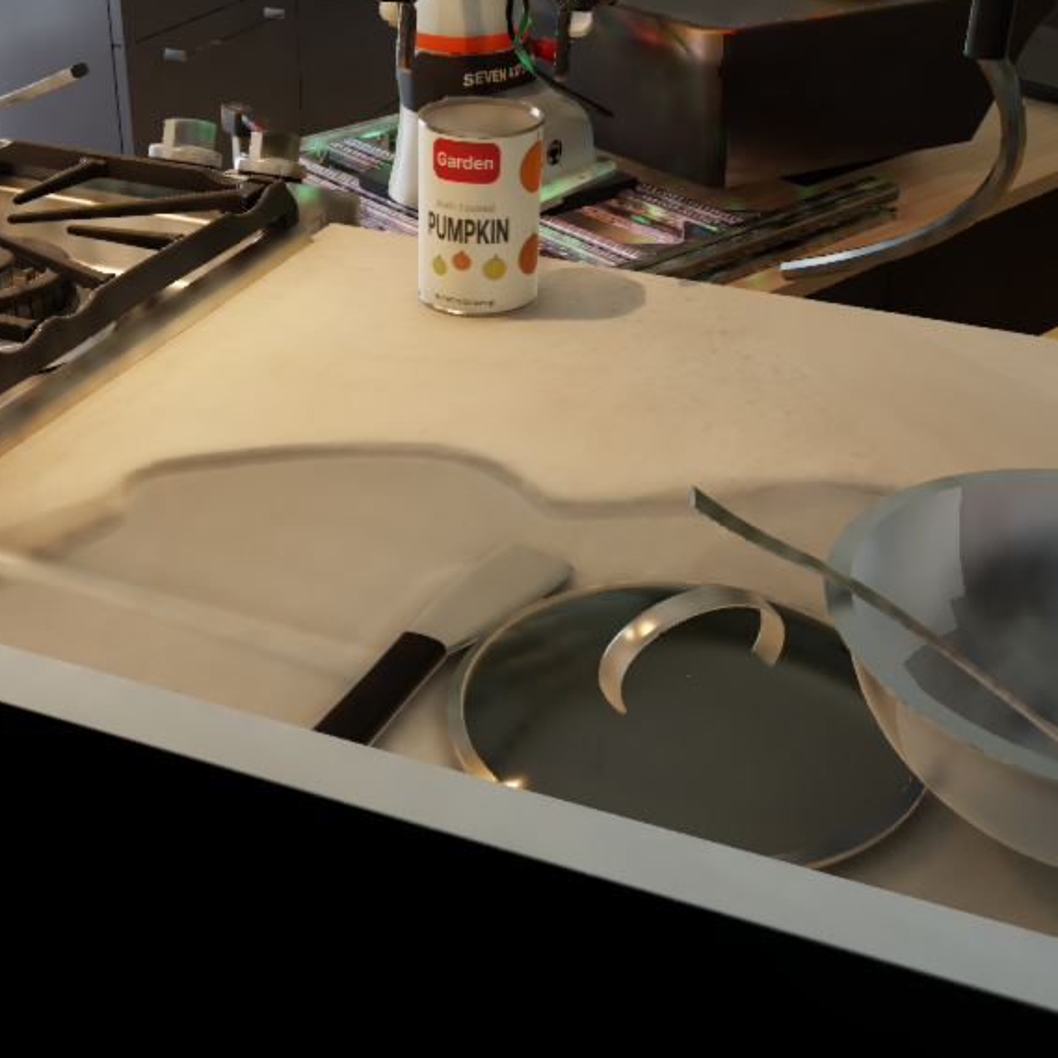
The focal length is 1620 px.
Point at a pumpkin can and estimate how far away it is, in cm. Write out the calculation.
Position in the image: (484, 231)
Edge pixels: (480, 97), (480, 317)
Span in pixels = 317 - 97 = 220 px
Physical span ≈ 13.5 cm
Depth = focal length * physical span / span in pixels = 1620 * 13.5 / 220 = 99.4 cm
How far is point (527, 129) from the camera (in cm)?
92.6
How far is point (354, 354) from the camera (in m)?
0.925
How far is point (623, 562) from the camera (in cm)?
73.0
